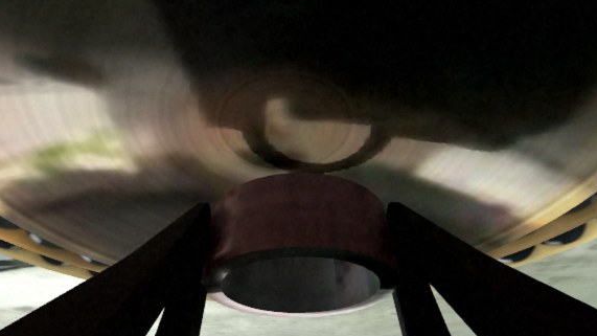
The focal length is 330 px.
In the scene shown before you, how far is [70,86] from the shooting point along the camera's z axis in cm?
9.2

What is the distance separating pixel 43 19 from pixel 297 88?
0.069 meters

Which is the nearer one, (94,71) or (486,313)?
(486,313)

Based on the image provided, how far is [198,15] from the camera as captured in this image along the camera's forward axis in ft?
0.267

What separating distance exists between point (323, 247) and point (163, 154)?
84 millimetres

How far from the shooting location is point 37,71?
8.5 cm

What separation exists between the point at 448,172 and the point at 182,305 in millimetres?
105

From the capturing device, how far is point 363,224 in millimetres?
77

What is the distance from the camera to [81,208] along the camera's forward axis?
0.428 ft

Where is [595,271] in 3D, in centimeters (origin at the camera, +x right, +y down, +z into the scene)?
(24.2, 8.4, 28.5)

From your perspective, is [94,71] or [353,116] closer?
[94,71]

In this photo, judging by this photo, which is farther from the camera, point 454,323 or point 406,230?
point 454,323

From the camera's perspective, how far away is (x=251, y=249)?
7.0 centimetres

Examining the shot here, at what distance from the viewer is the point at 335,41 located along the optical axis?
0.301 ft

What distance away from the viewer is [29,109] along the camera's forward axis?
9.3cm

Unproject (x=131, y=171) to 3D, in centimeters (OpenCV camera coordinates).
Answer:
(-6.7, 0.1, 12.7)

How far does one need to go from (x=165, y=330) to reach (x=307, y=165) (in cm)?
8.2
